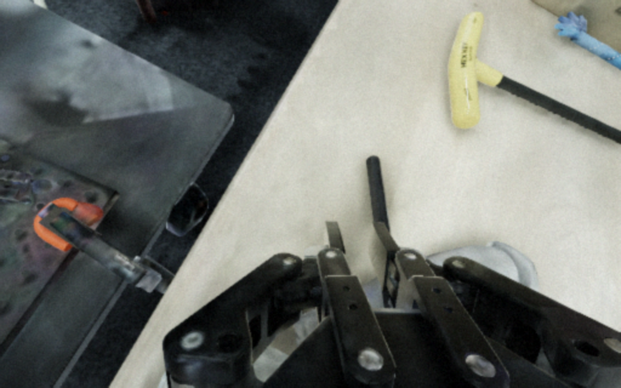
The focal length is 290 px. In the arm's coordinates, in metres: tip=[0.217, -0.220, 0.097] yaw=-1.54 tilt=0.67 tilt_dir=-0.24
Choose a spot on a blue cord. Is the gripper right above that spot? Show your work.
Blue cord: pixel (579, 33)
Going straight down, the gripper lands at: (338, 242)
Offset right in the image ≈ 0.288 m
Offset up in the image ≈ 0.252 m
Image right, in the arm's axes = (cos(yaw), sin(yaw)) = (cos(-1.54), sin(-1.54)) = (0.031, -1.000)
Image up, in the arm's axes = (-sin(yaw), cos(yaw)) = (1.000, 0.031)
Move = offset right · image right + offset up · image up = 0.288 · (0.031, -1.000) + 0.252 · (1.000, 0.031) = (0.261, -0.280) m
Goal = tip + move = (0.217, -0.220) + (0.261, -0.280) = (0.478, -0.500) m
Length of the move = √(0.261² + (-0.280)²) = 0.383 m
Lined up (within 0.02 m)? 0.383 ≥ 0.02, so no
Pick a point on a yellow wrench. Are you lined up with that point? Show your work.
Yellow wrench: pixel (462, 81)
Going straight down, the gripper lands at: (338, 242)
Offset right in the image ≈ 0.105 m
Offset up in the image ≈ 0.139 m
Image right, in the arm's axes = (cos(yaw), sin(yaw)) = (cos(-1.54), sin(-1.54)) = (0.031, -1.000)
Image up, in the arm's axes = (-sin(yaw), cos(yaw)) = (1.000, 0.031)
Move = offset right · image right + offset up · image up = 0.105 · (0.031, -1.000) + 0.139 · (1.000, 0.031) = (0.142, -0.101) m
Goal = tip + move = (0.217, -0.220) + (0.142, -0.101) = (0.359, -0.321) m
Length of the move = √(0.142² + (-0.101)²) = 0.174 m
Lined up (within 0.02 m)? 0.174 ≥ 0.02, so no
